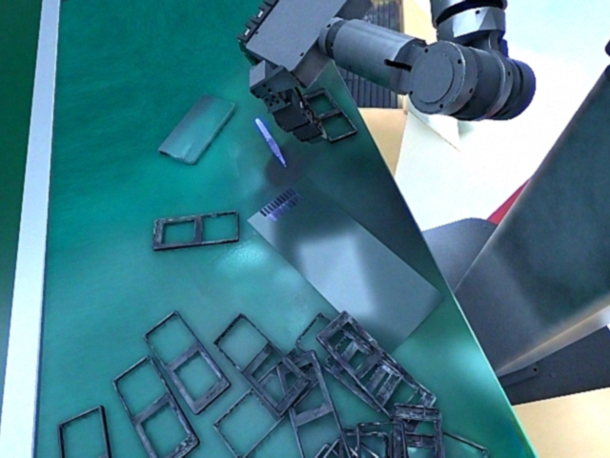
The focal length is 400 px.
Is the surface at x=261, y=402 nearer the camera than the surface at x=169, y=201 is? -> yep
Tell me how much more distant the surface at x=447, y=401 is than the surface at x=577, y=248. Round it. -> 4 inches
Tell me how far it is between the surface at x=447, y=401 and the surface at x=212, y=426. Round it. -> 11 inches
Checking: how far is the surface at x=279, y=2 from my camera right now? Round it. -> 20 inches
Tell me how far it is between the surface at x=261, y=402 and the surface at x=169, y=201. Round it. -> 13 inches
Estimate the camera's range to the surface at x=212, y=443. Round it. -> 18 inches
How far from the camera would you say the surface at x=212, y=426 is? Round it. -> 18 inches
